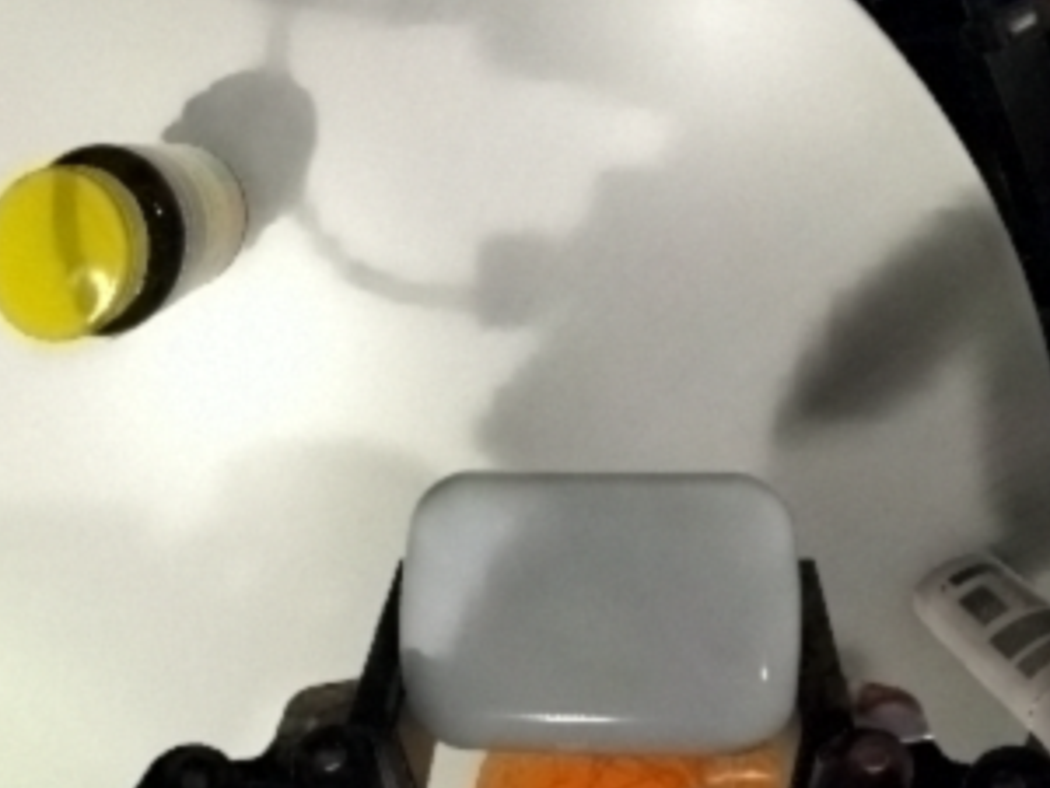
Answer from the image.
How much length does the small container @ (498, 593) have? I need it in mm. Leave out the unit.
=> 56
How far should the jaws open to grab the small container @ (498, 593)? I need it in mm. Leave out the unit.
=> 39
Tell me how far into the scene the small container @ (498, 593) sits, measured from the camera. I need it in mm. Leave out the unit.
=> 112
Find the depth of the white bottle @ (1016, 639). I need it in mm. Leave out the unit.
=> 307
